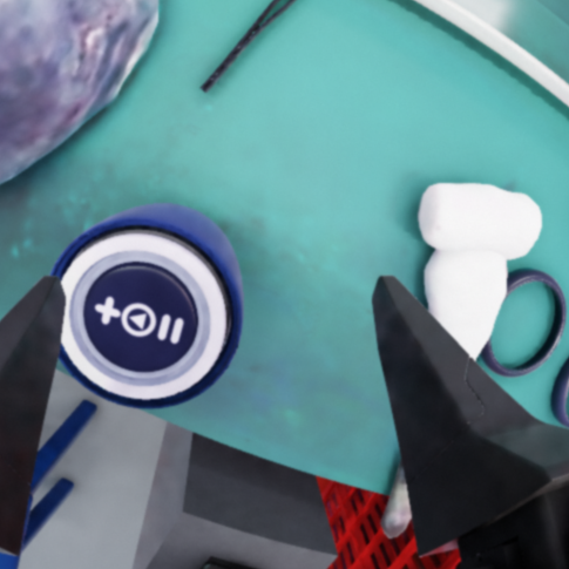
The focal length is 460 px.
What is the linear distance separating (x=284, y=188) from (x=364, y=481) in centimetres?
22.5

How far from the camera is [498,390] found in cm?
9.1

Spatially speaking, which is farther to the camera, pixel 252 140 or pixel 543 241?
pixel 543 241

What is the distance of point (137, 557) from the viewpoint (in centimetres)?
38.4

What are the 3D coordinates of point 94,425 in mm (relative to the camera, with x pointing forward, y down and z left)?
(936, 327, 413)

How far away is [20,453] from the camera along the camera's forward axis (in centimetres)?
9.2

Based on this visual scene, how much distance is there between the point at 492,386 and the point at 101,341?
0.148 metres

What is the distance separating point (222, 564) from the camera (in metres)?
0.329

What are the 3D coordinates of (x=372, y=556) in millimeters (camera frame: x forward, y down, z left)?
(535, 363, -126)

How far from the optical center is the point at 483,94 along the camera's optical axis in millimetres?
271

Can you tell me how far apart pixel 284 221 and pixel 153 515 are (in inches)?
13.37

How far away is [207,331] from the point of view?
7.25 inches

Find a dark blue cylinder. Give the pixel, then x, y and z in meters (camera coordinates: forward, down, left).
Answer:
(147, 288), at (0.176, 0.002, 0.054)

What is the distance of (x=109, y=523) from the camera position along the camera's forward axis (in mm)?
990

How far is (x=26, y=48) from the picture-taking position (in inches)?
6.26

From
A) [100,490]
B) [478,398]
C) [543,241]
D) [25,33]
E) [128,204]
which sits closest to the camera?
[478,398]

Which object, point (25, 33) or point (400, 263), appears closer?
point (25, 33)

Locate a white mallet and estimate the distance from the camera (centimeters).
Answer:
(449, 214), 24.1 centimeters

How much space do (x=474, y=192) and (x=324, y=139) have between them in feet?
0.313
